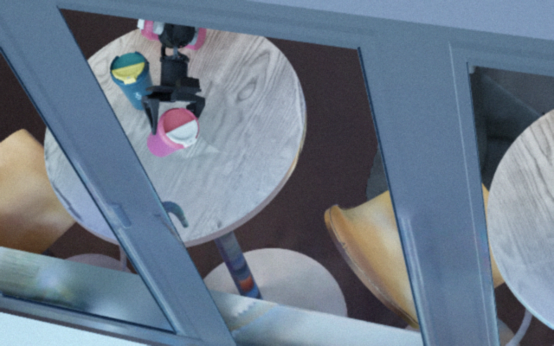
Report the point-to-point distance between the spot at pixel (356, 236) and the spot at pixel (496, 149). Report lengths in meters.
Answer:
0.84
Depth reading at the spot at pixel (47, 245)? Report lengths in meters.
Answer:
3.33
Relative to the camera, is the spot at pixel (181, 146) farther off than the spot at pixel (496, 149)? (yes/no)
Answer:
no
camera to the spot at pixel (356, 236) distance pls
Report lengths in meters.
Answer:
3.01
For this image, determine the depth of the spot at pixel (479, 156). Report lengths in meters.
Answer:
3.59
Where along the depth axis is the spot at pixel (353, 213), counting from the camera? Report lengths in meters.
Answer:
3.07
